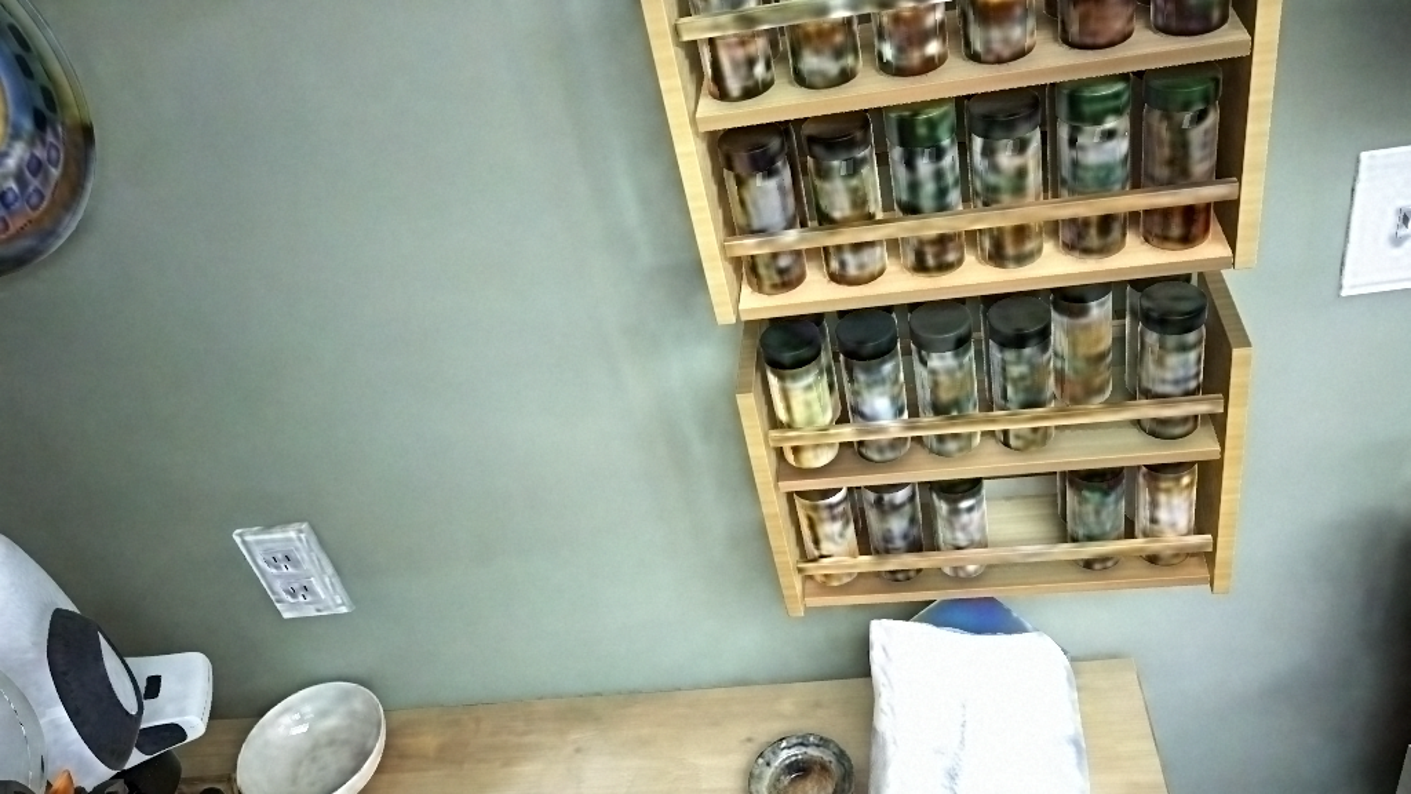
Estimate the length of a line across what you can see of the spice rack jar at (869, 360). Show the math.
True size ≈ 7.5 cm
Edge pixels: (863, 310), (877, 420)
Apparent size = sqrt((877 - 863)^2 + (420 - 310)^2) = 111 px
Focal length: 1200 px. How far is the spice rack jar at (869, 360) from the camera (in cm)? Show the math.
Depth = focal length * true size / apparent size = 1200 * 7.5 / 111 = 81.1 cm
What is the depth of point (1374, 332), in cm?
86.3
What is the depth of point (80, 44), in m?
0.780
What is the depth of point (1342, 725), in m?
1.143
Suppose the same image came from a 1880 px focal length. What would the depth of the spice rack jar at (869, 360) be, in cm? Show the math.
Depth = focal length * true size / apparent size = 1880 * 7.5 / 111 = 127.0 cm
